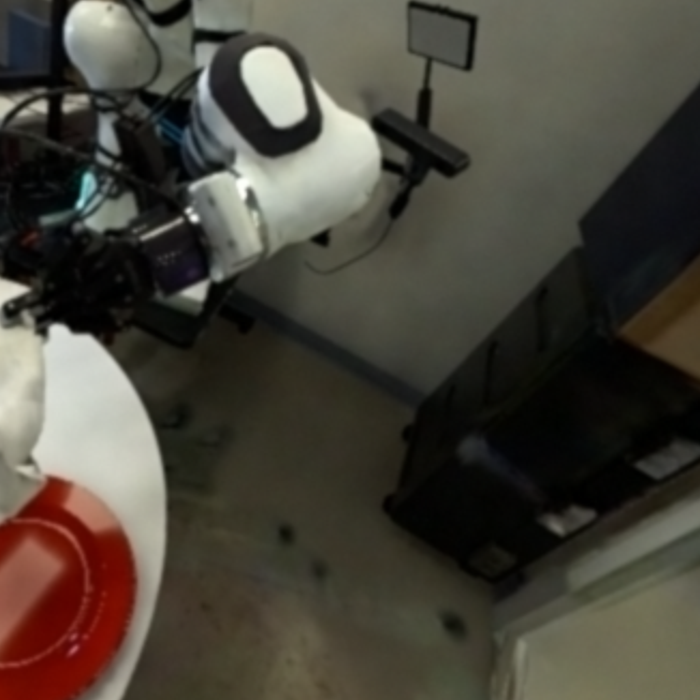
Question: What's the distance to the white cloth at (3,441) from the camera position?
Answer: 0.29 metres.

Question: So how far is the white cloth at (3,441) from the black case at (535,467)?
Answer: 1.34 metres.

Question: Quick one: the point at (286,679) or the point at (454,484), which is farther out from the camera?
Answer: The point at (454,484).

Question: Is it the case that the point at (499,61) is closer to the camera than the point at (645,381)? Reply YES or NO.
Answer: NO.

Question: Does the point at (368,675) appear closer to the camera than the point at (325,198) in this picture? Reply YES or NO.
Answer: NO.

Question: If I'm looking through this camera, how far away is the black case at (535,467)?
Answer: 1.45 metres.

